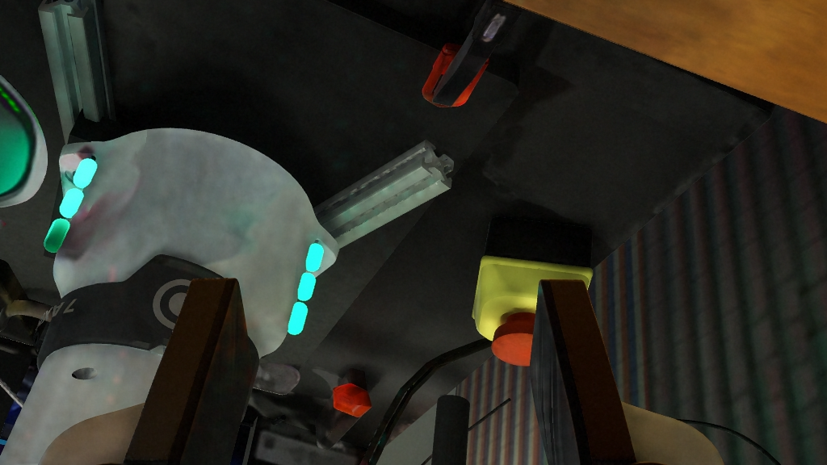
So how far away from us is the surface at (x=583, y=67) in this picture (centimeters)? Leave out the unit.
51.5
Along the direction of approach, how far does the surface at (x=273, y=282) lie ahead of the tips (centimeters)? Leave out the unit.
29.7
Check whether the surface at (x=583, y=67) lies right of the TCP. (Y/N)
Y.
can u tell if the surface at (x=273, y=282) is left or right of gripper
left
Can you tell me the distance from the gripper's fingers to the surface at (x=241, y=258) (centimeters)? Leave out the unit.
36.8
